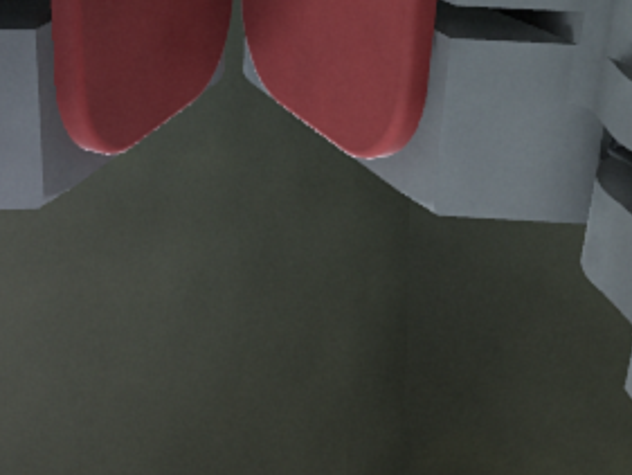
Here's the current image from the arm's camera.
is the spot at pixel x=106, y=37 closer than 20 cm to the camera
yep

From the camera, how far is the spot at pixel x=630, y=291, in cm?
roughly 9.4 cm

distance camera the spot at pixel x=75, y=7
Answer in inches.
roughly 3.8 in

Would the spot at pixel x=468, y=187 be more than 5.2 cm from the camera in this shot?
yep

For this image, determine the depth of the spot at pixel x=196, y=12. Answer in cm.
roughly 11.7 cm

